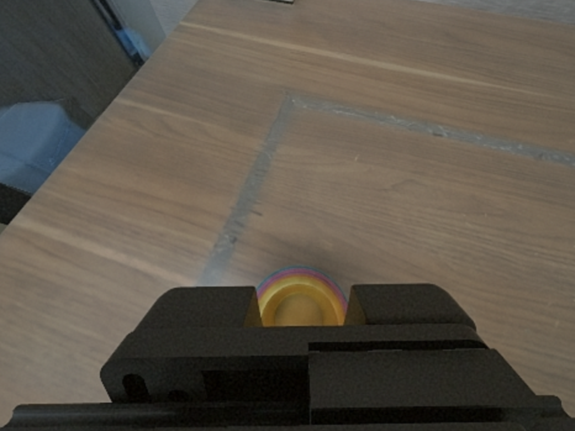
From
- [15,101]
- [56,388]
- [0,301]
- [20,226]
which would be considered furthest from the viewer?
[15,101]

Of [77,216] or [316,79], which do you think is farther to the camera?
[316,79]

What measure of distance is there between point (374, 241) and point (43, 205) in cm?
34.3

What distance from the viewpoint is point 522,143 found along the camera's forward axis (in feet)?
0.834

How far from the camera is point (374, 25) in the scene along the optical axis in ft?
1.116

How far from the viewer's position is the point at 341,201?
238 millimetres

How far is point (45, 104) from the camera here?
3.303 feet

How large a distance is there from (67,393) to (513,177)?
1.505 feet

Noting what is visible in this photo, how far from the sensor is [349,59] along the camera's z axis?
1.032 ft

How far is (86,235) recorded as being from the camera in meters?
0.238

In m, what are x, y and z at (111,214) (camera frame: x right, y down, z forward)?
(-0.180, -0.002, 0.245)

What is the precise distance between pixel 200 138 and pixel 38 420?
27.7cm

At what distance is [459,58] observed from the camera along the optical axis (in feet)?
1.010

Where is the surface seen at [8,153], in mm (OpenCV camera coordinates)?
(-1065, -240, 920)

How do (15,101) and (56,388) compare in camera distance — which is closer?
(56,388)

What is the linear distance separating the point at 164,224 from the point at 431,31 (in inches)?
17.95

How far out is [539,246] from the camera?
0.213 metres

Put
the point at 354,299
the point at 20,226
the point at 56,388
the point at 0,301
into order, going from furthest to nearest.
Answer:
1. the point at 20,226
2. the point at 0,301
3. the point at 56,388
4. the point at 354,299

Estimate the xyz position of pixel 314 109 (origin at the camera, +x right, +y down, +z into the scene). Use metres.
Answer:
(0.035, -0.135, 0.285)

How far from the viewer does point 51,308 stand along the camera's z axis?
215 millimetres

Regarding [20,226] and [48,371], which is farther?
[20,226]

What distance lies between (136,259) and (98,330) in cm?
6.2

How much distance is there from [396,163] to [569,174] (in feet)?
0.613
